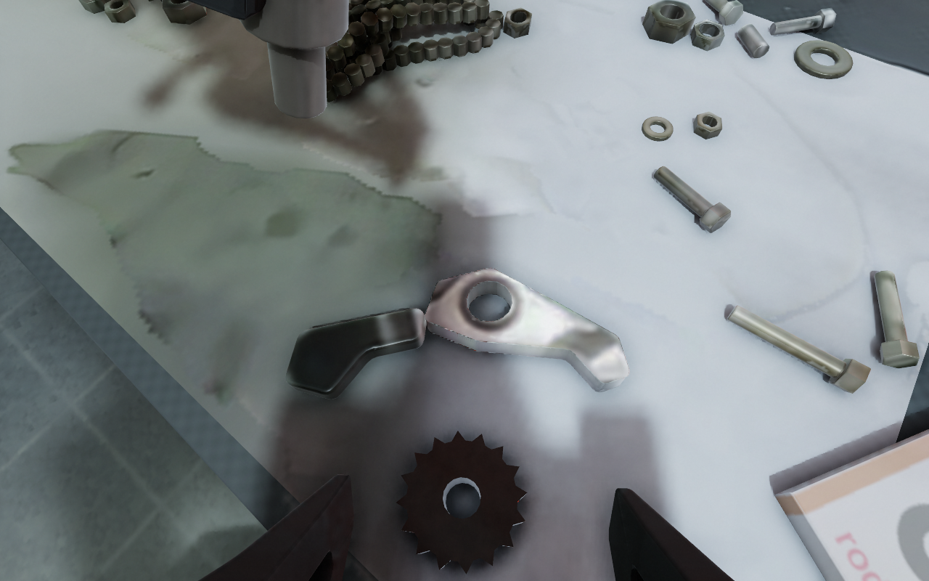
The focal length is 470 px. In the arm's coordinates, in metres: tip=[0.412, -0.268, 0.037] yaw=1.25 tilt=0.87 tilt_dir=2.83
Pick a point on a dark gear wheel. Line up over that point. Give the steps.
Dark gear wheel: pixel (473, 463)
Going straight down, the gripper lands at: (480, 507)
Offset right in the picture ≈ -0.001 m
Offset up in the picture ≈ 0.010 m
Picture right, in the arm's axes = (cos(yaw), sin(yaw)) = (cos(1.25), sin(1.25)) = (0.315, 0.949)
Picture up, in the arm's axes = (-sin(yaw), cos(yaw)) = (-0.949, 0.315)
Move = offset right × picture right + offset up × picture up = -0.001 × (0.315, 0.949) + 0.010 × (-0.949, 0.315) = (-0.010, 0.002) m
Target = tip + move = (0.412, -0.268) + (-0.010, 0.002) = (0.402, -0.266) m
Length of the move = √((-0.010)² + 0.002²) = 0.010 m
Lined up already (within 0.02 m)? 0.010 < 0.02, so yes
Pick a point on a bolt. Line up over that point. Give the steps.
Bolt: pixel (840, 372)
Going straight down, the gripper lands at: (480, 507)
Offset right in the picture ≈ 0.101 m
Offset up in the picture ≈ 0.040 m
Picture right, in the arm's axes = (cos(yaw), sin(yaw)) = (cos(1.25), sin(1.25)) = (0.315, 0.949)
Picture up, in the arm's axes = (-sin(yaw), cos(yaw)) = (-0.949, 0.315)
Move = offset right × picture right + offset up × picture up = 0.101 × (0.315, 0.949) + 0.040 × (-0.949, 0.315) = (-0.006, 0.108) m
Target = tip + move = (0.412, -0.268) + (-0.006, 0.108) = (0.406, -0.160) m
Length of the move = √((-0.006)² + 0.108²) = 0.108 m
Lined up already (within 0.02 m)? 0.108 ≥ 0.02, so no
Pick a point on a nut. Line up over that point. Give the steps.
Nut: pixel (666, 27)
Going straight down, the gripper lands at: (480, 507)
Offset right in the picture ≈ 0.076 m
Offset up in the picture ≈ 0.195 m
Picture right, in the arm's axes = (cos(yaw), sin(yaw)) = (cos(1.25), sin(1.25)) = (0.315, 0.949)
Picture up, in the arm's axes = (-sin(yaw), cos(yaw)) = (-0.949, 0.315)
Move = offset right × picture right + offset up × picture up = 0.076 × (0.315, 0.949) + 0.195 × (-0.949, 0.315) = (-0.161, 0.134) m
Target = tip + move = (0.412, -0.268) + (-0.161, 0.134) = (0.251, -0.134) m
Length of the move = √((-0.161)² + 0.134²) = 0.209 m
Lined up already (within 0.02 m)? 0.209 ≥ 0.02, so no
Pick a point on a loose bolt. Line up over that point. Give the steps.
Loose bolt: pixel (896, 350)
Going straight down, the gripper lands at: (480, 507)
Offset right in the picture ≈ 0.118 m
Offset up in the picture ≈ 0.047 m
Picture right, in the arm's axes = (cos(yaw), sin(yaw)) = (cos(1.25), sin(1.25)) = (0.315, 0.949)
Picture up, in the arm's axes = (-sin(yaw), cos(yaw)) = (-0.949, 0.315)
Move = offset right × picture right + offset up × picture up = 0.118 × (0.315, 0.949) + 0.047 × (-0.949, 0.315) = (-0.007, 0.127) m
Target = tip + move = (0.412, -0.268) + (-0.007, 0.127) = (0.405, -0.141) m
Length of the move = √((-0.007)² + 0.127²) = 0.127 m
Lined up already (within 0.02 m)? 0.127 ≥ 0.02, so no
